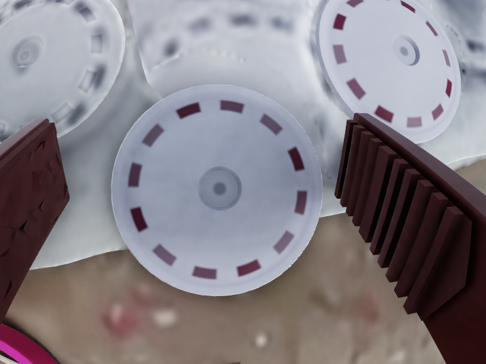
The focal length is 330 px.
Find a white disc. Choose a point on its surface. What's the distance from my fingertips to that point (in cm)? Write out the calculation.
Where the fingertips would meet: pixel (202, 157), depth ≈ 7.7 cm
White disc: pixel (180, 197), depth ≈ 7.5 cm
Forward = object depth - fingertip depth = 7.5 - 7.7 = -0.2 cm
Right of the fingertips ≈ -0.5 cm
Down from the fingertips ≈ 0.9 cm
Total distance = sqrt(forward^2 + right^2 + down^2) = sqrt((-0.2)^2 + (-0.5)^2 + 0.9^2) = 1.0 cm
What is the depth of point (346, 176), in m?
0.072
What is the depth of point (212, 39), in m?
0.083
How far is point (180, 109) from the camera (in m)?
0.080
